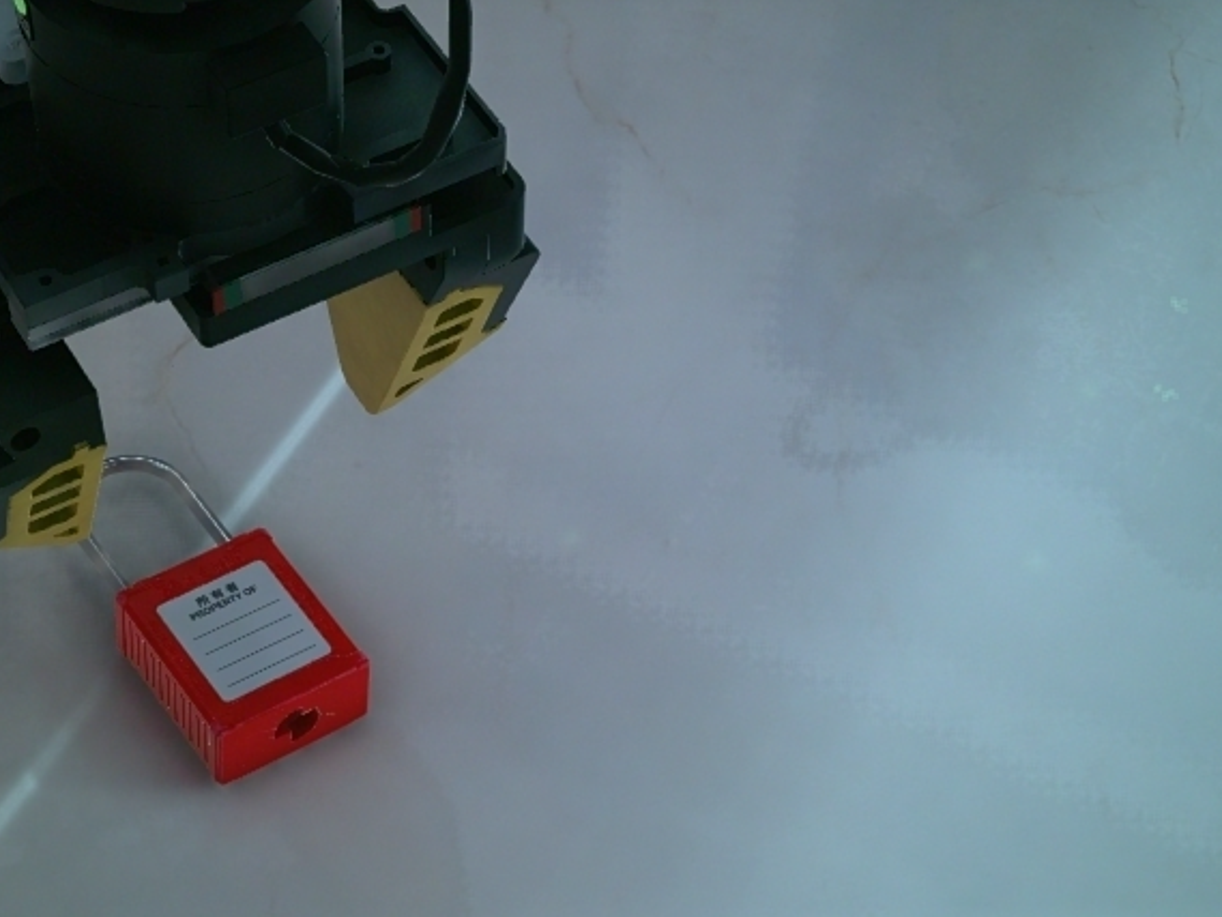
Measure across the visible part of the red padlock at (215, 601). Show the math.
Physical size ≈ 4.2 cm
Edge pixels: (131, 663), (283, 552)
Size in the image = sqrt((283 - 131)^2 + (663 - 552)^2) = 188 px
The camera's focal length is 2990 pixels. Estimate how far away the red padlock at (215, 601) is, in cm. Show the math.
Depth = focal length * physical size / size in the image = 2990 * 4.2 / 188 = 66.8 cm
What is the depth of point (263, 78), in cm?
50.6
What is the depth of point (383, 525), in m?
0.706
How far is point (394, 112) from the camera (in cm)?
56.7
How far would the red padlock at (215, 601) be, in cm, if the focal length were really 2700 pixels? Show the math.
Depth = focal length * physical size / size in the image = 2700 * 4.2 / 188 = 60.3 cm
